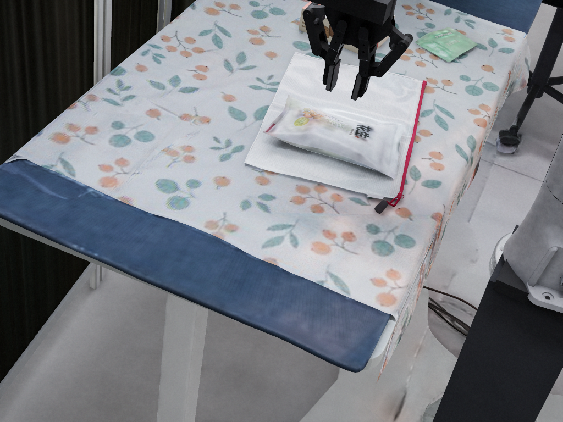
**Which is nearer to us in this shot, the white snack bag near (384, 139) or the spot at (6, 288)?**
The white snack bag near (384, 139), I think.

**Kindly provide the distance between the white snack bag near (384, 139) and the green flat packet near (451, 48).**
Around 0.37 meters, point to point.

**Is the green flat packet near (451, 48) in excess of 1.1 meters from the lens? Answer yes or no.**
Yes

